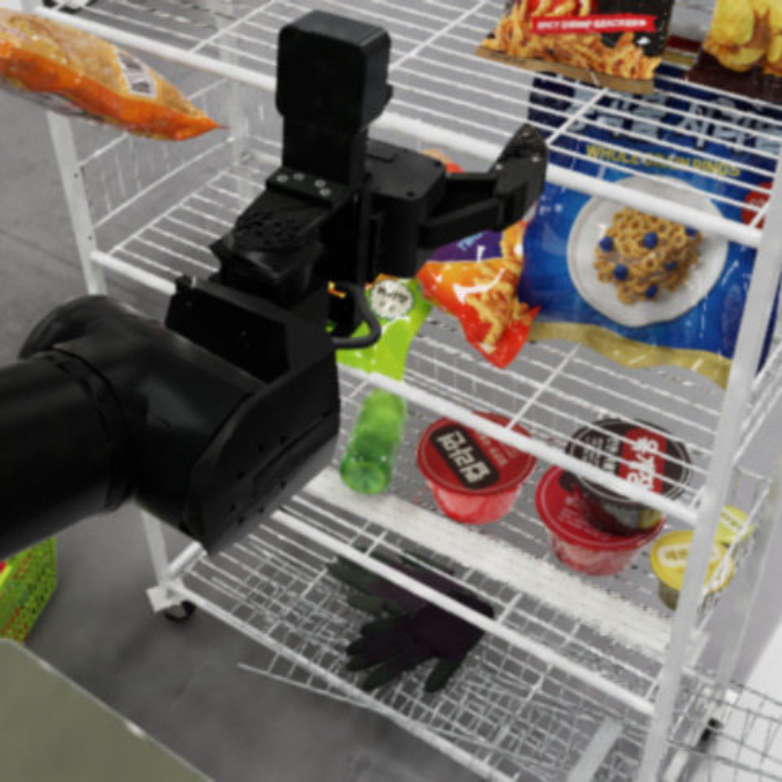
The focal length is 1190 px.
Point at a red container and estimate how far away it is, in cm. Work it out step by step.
Location: (553, 512)
Endpoints: (536, 504), (641, 552)
Span in the image = sqrt((641 - 536)^2 + (552 - 504)^2) = 115 px
Physical span: about 11.7 cm
Distance from the camera = focal length * physical span / span in the image = 1190 * 11.7 / 115 = 121.1 cm
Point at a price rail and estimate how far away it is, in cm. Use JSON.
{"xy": [473, 556], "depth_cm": 125.7}
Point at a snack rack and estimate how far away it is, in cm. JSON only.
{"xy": [722, 466], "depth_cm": 89.1}
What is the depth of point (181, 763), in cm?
121.4
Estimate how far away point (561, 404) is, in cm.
195.2
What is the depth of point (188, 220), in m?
2.385
